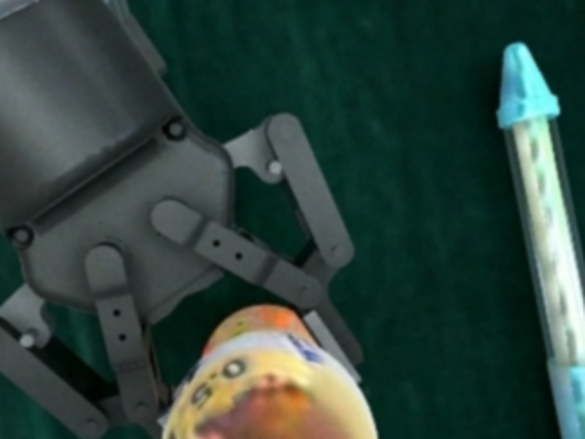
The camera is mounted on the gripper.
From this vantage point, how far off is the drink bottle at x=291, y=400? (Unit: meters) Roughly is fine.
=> 0.14 m
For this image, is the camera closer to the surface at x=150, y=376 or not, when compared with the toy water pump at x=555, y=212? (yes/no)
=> Yes
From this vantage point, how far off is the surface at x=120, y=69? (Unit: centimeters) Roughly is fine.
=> 16 cm
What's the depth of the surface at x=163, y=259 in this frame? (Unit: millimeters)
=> 185 mm
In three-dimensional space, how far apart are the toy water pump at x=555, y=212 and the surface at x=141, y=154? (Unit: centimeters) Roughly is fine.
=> 22 cm
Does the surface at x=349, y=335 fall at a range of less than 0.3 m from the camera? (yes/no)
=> Yes
